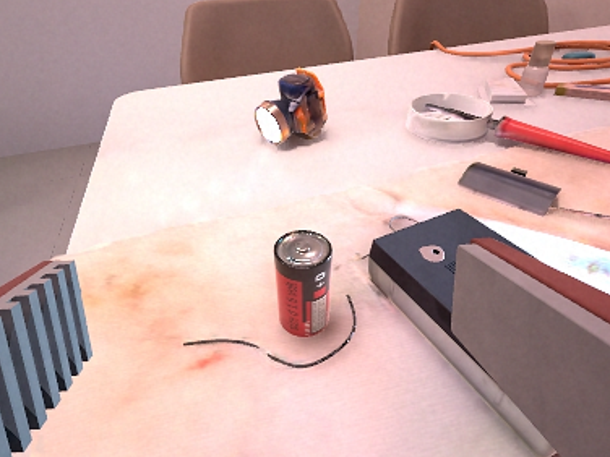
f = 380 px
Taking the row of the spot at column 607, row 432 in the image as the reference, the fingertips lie above it.
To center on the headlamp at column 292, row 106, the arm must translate right.
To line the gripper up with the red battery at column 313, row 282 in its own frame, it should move 3 cm to the right and 5 cm down.
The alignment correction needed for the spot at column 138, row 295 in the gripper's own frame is 9 cm to the left and 9 cm down.
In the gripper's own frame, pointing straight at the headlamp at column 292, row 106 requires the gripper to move up.
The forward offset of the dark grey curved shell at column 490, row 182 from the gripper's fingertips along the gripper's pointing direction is 25 cm.
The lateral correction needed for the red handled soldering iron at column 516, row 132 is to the right.
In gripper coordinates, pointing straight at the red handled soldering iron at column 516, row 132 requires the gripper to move up.
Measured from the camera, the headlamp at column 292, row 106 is 41 cm away.
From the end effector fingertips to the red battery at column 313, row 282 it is 13 cm.
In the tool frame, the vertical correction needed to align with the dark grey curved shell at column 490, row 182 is 2 cm down.
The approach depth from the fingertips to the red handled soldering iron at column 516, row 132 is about 33 cm.
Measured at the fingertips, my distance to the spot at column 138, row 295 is 21 cm.
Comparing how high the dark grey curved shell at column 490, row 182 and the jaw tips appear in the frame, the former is higher.
